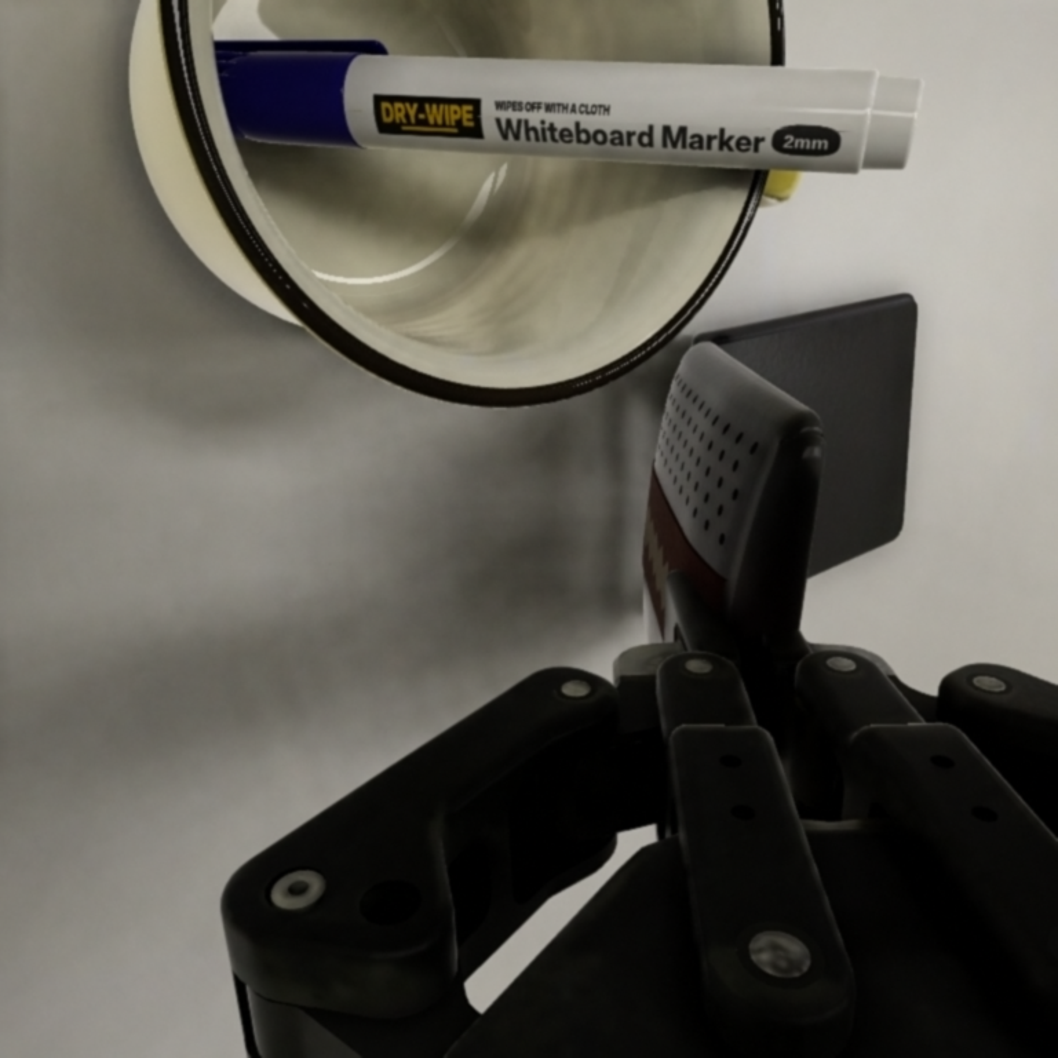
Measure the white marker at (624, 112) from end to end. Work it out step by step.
True span ≈ 9.2 cm
Edge pixels: (344, 103), (917, 123)
Apparent span = √((917 − 344)² + (123 − 103)²) = 573 px
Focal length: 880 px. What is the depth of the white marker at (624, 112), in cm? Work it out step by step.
Distance from the camera = focal length × true span ÷ apparent span = 880 × 9.2 ÷ 573 = 14.1 cm
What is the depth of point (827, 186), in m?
0.268
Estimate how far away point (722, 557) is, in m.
0.148
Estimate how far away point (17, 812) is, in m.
0.205
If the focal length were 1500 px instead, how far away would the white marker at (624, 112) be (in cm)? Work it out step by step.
Distance from the camera = focal length × true span ÷ apparent span = 1500 × 9.2 ÷ 573 = 24.1 cm
